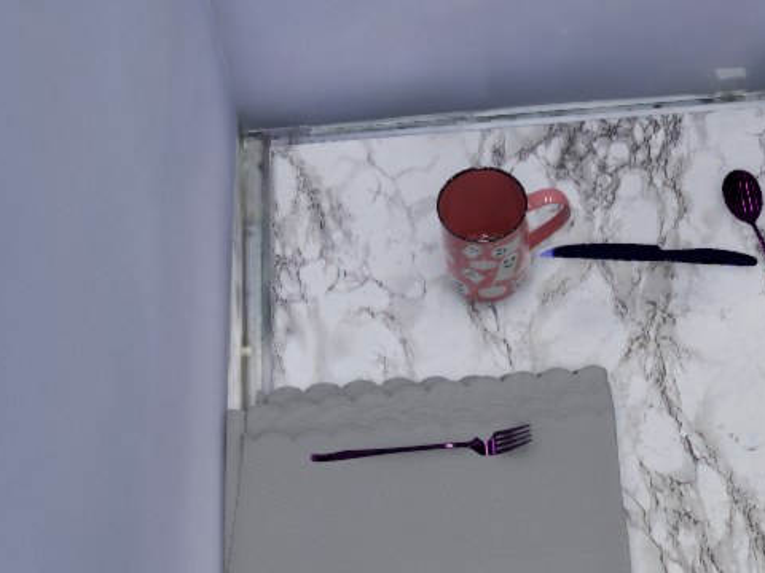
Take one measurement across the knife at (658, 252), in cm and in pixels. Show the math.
True size ≈ 20.4 cm
Edge pixels: (551, 248), (755, 257)
Size in pixels = √((755 - 551)² + (257 - 248)²) = 204 px
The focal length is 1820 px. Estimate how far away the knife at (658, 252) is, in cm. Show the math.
Distance = focal length × true size / size in pixels = 1820 × 20.4 / 204 = 182.0 cm
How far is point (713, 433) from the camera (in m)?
1.742
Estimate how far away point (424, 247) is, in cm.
187.7
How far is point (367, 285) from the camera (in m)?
1.859
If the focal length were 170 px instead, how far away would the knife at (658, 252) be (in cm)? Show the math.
Distance = focal length × true size / size in pixels = 170 × 20.4 / 204 = 17.0 cm
